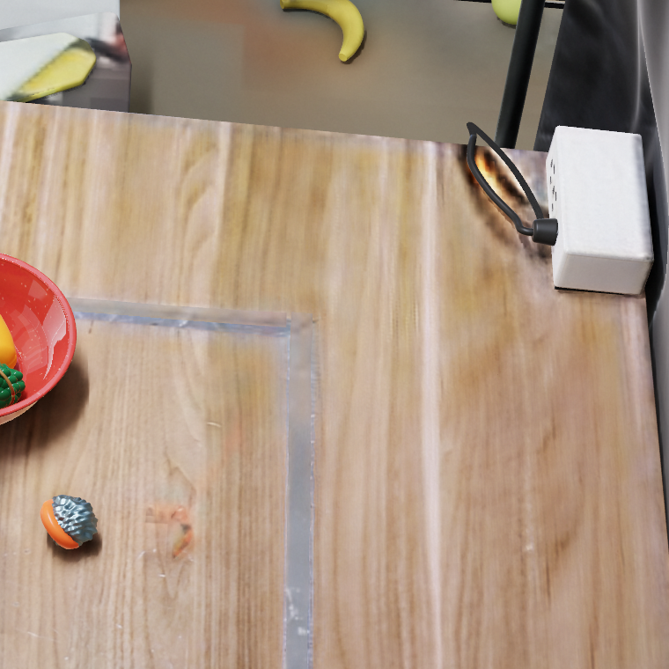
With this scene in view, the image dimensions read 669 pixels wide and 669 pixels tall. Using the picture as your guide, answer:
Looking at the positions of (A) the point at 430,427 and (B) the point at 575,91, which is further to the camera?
(B) the point at 575,91

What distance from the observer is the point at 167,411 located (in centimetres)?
186.3

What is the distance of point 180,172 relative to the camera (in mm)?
2023

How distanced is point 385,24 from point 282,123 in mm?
252

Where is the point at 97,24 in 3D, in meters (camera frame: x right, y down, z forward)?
(-0.274, -0.358, 2.901)

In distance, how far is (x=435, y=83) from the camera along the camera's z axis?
133.64 inches

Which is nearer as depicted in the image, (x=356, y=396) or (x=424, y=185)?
(x=356, y=396)

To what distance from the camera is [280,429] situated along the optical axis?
6.116ft

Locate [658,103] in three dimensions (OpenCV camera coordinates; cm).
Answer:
(24.8, -17.7, 193.1)

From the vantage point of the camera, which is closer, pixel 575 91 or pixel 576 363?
pixel 576 363

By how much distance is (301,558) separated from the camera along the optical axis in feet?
5.873

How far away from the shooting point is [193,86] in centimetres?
333.8

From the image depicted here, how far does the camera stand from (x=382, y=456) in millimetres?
1858

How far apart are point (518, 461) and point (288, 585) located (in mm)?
211

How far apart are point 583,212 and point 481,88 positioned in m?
1.439

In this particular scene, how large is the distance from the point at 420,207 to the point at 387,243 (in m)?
0.050

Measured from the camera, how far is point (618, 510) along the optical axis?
1.850 meters

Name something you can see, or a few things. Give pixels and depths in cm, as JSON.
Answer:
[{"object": "toy banana", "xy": [346, 21], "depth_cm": 341.4}, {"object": "white power outlet box", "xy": [614, 231], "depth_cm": 197.0}]
